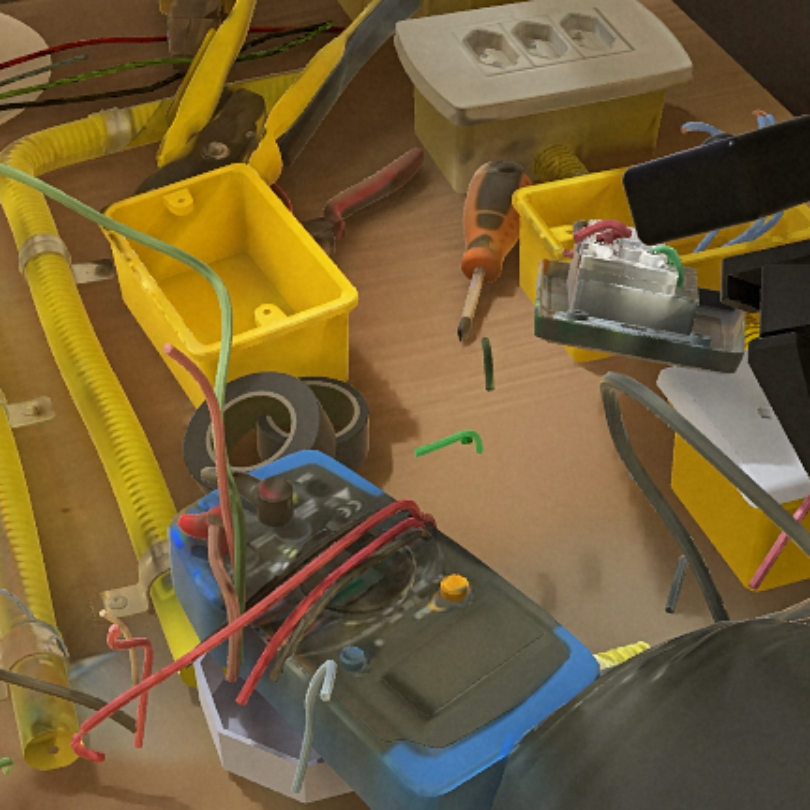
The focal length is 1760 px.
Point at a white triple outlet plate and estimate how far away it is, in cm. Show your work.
Pixel: (475, 64)
Edges: (410, 77), (674, 36)
Size in the image = √((674 − 410)² + (77 − 36)²) = 267 px
Actual size ≈ 12.2 cm
Depth = focal length × actual size / size in the image = 1760 × 12.2 / 267 = 80.4 cm
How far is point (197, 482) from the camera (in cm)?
63.7
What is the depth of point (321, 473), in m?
0.583
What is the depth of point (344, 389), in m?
0.668
